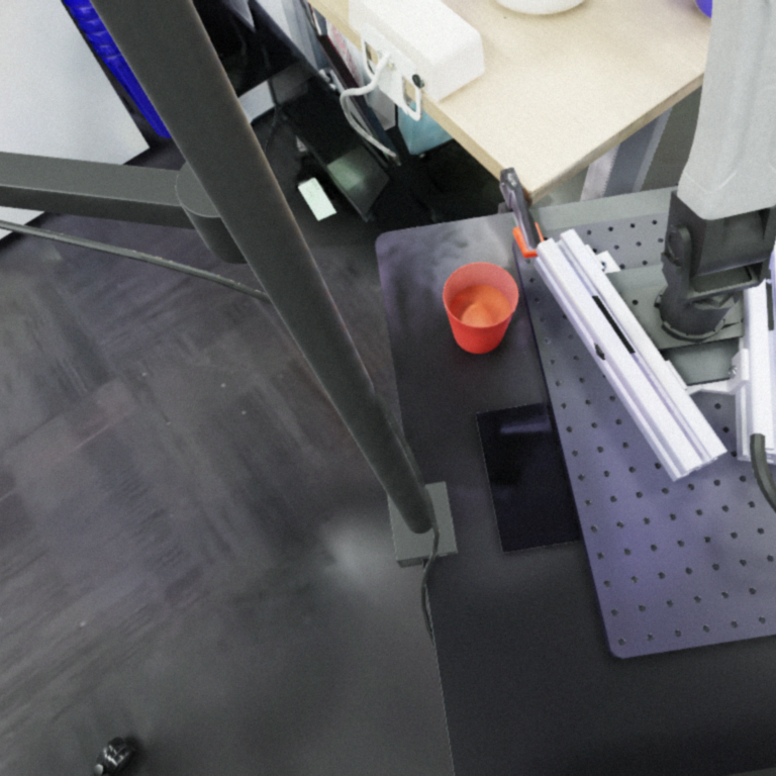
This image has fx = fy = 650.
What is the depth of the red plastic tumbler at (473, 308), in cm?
68.7
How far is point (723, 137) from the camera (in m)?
0.492
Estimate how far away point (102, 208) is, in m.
0.333
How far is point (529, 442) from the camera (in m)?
0.661
